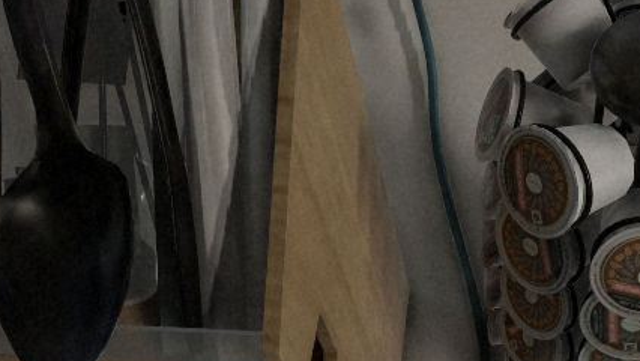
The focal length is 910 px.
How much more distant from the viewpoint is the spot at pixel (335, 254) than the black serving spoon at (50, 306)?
2.7in.
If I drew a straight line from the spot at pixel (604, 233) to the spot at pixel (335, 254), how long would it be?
5.4in.
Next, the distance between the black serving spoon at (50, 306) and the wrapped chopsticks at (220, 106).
4.3in.
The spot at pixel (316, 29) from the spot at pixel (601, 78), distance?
5.1in.
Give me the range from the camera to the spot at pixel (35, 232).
16.0in.
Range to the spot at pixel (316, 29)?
15.9in.
